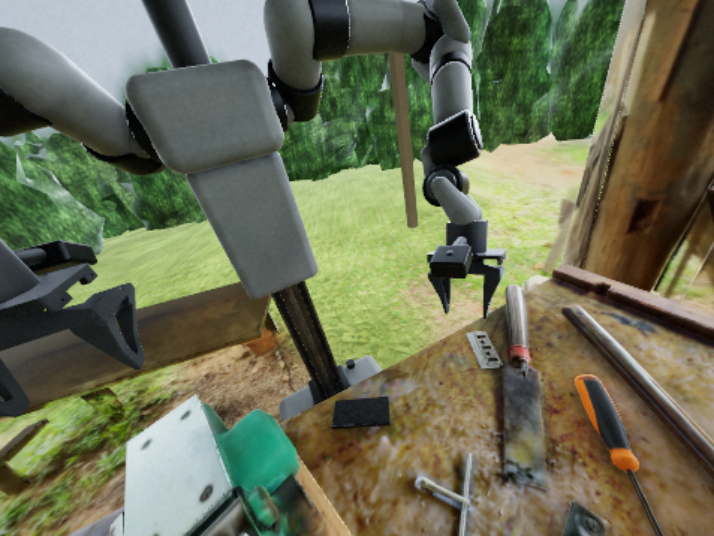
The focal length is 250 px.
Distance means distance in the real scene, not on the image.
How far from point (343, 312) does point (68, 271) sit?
167.0 centimetres

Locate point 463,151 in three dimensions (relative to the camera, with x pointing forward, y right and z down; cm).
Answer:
(33.9, 14.3, -15.4)

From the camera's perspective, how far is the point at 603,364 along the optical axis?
372 millimetres

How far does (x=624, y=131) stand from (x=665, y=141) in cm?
13.2

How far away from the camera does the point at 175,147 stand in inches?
15.55

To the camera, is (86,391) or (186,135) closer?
(186,135)

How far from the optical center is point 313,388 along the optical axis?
101.3cm

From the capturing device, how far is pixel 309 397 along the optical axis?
107.8 centimetres

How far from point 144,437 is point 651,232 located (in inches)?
47.84

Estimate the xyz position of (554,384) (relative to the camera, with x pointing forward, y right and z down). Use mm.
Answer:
(363, 293, 173)

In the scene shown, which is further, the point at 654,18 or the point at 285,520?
the point at 654,18

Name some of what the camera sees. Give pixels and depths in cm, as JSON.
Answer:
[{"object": "black rectangular block", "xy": [361, 416], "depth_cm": 37.7}, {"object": "tall weathered boards", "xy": [577, 243], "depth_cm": 85.2}, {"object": "grey slotted metal plate", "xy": [479, 355], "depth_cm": 42.7}, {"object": "wide chisel", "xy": [523, 463], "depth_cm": 29.0}, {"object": "notched wooden batten", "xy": [660, 306], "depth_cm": 41.3}]

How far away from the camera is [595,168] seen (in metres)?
0.647

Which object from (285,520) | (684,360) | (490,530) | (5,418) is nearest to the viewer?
(285,520)

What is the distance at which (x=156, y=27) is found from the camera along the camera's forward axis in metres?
0.382

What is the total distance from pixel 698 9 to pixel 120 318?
913 millimetres

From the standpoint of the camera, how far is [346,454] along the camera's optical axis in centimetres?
34.3

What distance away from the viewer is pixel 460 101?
1.186 ft
